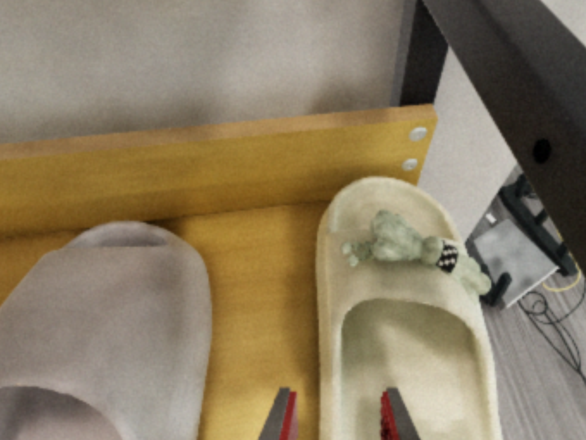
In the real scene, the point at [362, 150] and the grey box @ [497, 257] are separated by 0.88 m, point to point.
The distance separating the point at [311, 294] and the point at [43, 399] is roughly 0.16 m.
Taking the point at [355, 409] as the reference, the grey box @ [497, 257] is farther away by 0.74 m.
